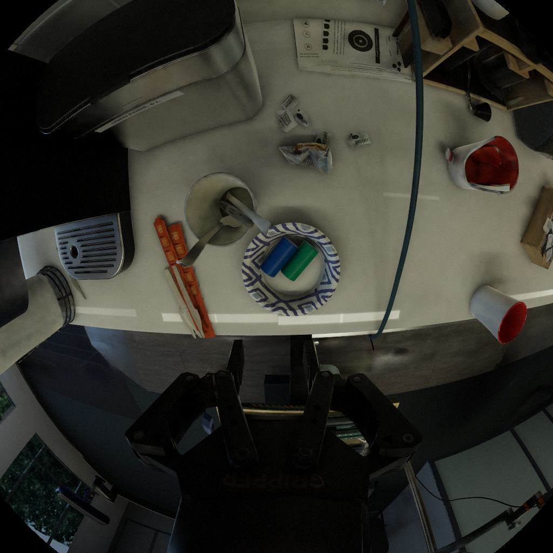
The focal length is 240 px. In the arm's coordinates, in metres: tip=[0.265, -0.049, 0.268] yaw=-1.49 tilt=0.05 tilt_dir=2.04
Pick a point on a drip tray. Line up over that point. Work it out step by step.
Drip tray: at (83, 253)
Spot straight below the gripper: (282, 268)
Offset right in the picture: about -0.387 m
Offset up in the picture: about 0.035 m
Picture right, in the arm's axes = (cos(yaw), sin(yaw)) = (cos(-1.49), sin(-1.49)) = (0.081, -0.997)
Picture up, in the arm's axes = (-sin(yaw), cos(yaw)) = (0.997, 0.081)
Move = offset right * picture right + offset up * picture up = -0.387 * (0.081, -0.997) + 0.035 * (0.997, 0.081) = (0.004, 0.389) m
New position = tip + move = (0.265, -0.049) + (0.004, 0.389) = (0.269, 0.340) m
Distance to move = sqrt(0.004^2 + 0.389^2) = 0.389 m
Lined up to begin with (within 0.02 m)? 0.389 >= 0.02, so no
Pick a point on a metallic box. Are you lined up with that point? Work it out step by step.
Metallic box: at (183, 69)
Spot straight below the gripper: (282, 268)
Offset right in the picture: about -0.081 m
Offset up in the picture: about 0.234 m
Picture right, in the arm's axes = (cos(yaw), sin(yaw)) = (cos(-1.49), sin(-1.49)) = (0.081, -0.997)
Picture up, in the arm's axes = (-sin(yaw), cos(yaw)) = (0.997, 0.081)
Move = offset right * picture right + offset up * picture up = -0.081 * (0.081, -0.997) + 0.234 * (0.997, 0.081) = (0.227, 0.100) m
New position = tip + move = (0.265, -0.049) + (0.227, 0.100) = (0.492, 0.051) m
Distance to move = sqrt(0.227^2 + 0.100^2) = 0.248 m
Lined up (within 0.02 m)? 0.248 >= 0.02, so no
